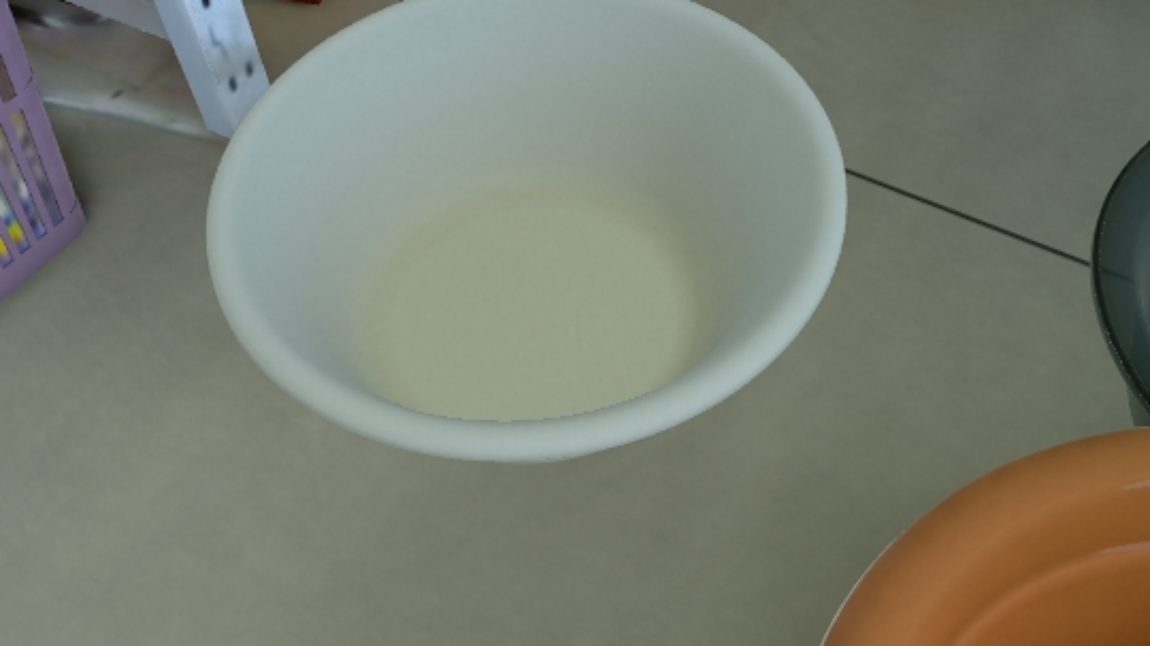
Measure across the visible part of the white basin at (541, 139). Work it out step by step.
True size ≈ 28.5 cm
Edge pixels: (217, 296), (836, 141)
Size in the image = √((836 - 217)² + (296 - 141)²) = 638 px
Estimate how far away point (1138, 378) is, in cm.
41.0
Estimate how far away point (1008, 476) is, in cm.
35.1
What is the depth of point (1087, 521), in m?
0.352
